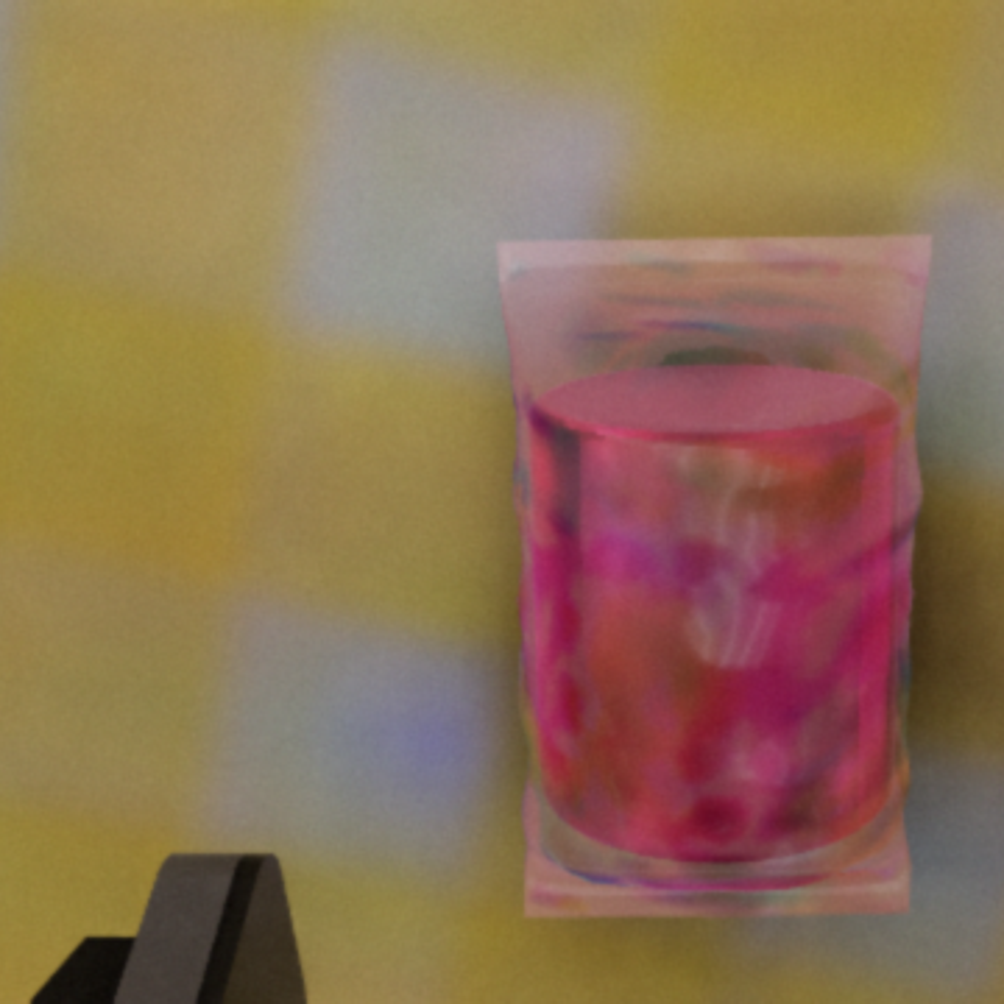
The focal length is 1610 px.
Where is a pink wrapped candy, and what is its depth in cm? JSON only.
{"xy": [704, 397], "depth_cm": 12.0}
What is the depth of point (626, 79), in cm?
14.3
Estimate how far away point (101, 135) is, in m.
0.145
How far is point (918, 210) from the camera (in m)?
0.145
